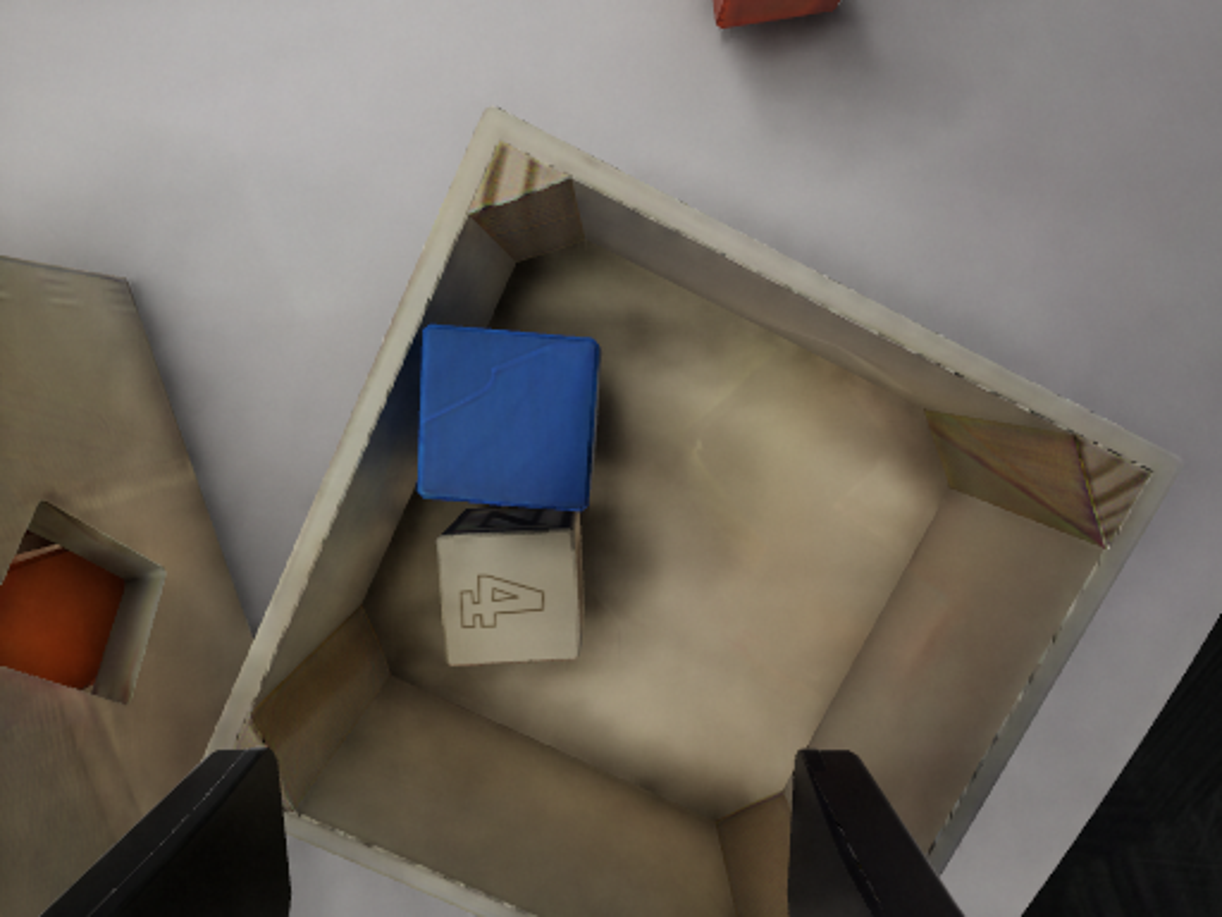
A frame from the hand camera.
I'm about to grab the blue block seen at <485, 447>. How wide is it, in cm? Digits only.
2.9

